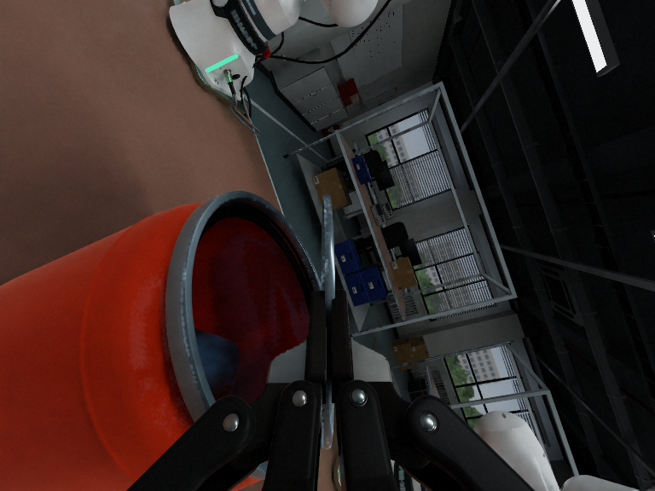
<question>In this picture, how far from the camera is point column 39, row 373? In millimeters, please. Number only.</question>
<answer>117</answer>
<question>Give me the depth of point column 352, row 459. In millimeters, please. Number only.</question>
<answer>68</answer>
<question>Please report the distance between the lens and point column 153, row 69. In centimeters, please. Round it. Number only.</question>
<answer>46</answer>
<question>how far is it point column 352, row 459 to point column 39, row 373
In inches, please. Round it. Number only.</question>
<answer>5</answer>
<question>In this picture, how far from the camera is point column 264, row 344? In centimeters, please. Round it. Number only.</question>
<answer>27</answer>
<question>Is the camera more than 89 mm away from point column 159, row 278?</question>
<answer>Yes</answer>
